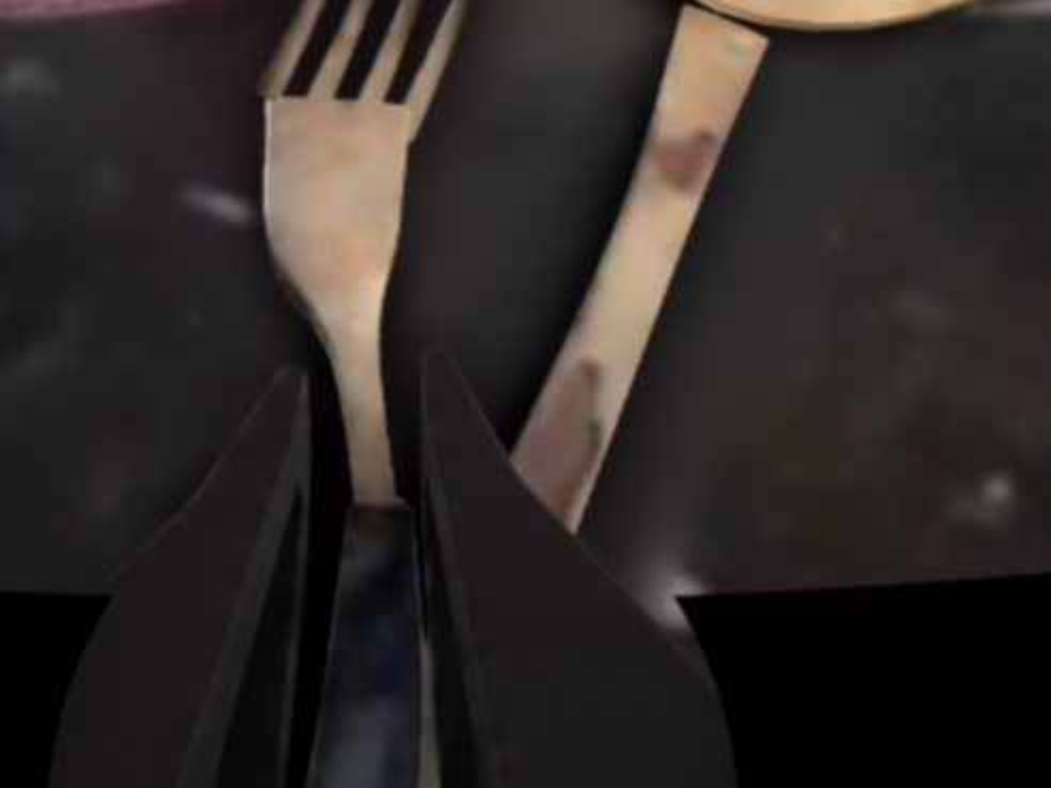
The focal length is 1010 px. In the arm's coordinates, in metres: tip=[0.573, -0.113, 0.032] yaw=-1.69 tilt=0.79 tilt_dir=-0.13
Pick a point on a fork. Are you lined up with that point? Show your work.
Fork: at (342, 199)
Where the gripper would land, going straight down: (366, 390)
Error right in the image: about -0.004 m
Error up in the image: about 0.029 m
Image right, in the arm's axes = (cos(yaw), sin(yaw)) = (cos(-1.69), sin(-1.69)) = (-0.119, -0.993)
Image up, in the arm's axes = (-sin(yaw), cos(yaw)) = (0.993, -0.119)
Move = error right * image right + error up * image up = -0.004 * (-0.119, -0.993) + 0.029 * (0.993, -0.119) = (0.029, 0.001) m
New position = tip + move = (0.573, -0.113) + (0.029, 0.001) = (0.602, -0.112) m
Length of the move = sqrt(0.029^2 + 0.001^2) = 0.029 m
Lined up (within 0.02 m)? 0.029 >= 0.02, so no
